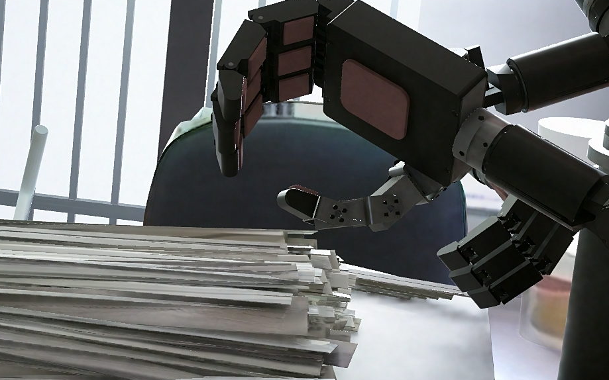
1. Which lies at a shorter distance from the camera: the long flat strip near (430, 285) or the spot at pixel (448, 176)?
the spot at pixel (448, 176)
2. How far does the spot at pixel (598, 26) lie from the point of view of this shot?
approximately 7.9 ft
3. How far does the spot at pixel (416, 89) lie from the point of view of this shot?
approximately 4.6 ft
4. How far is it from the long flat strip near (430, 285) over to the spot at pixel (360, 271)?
approximately 0.3 ft
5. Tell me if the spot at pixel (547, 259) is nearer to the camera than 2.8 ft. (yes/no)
no
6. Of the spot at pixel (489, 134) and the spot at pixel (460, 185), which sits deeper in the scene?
the spot at pixel (460, 185)
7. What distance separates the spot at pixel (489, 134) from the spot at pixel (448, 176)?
approximately 0.2 ft
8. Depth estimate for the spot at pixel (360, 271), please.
approximately 7.1 ft
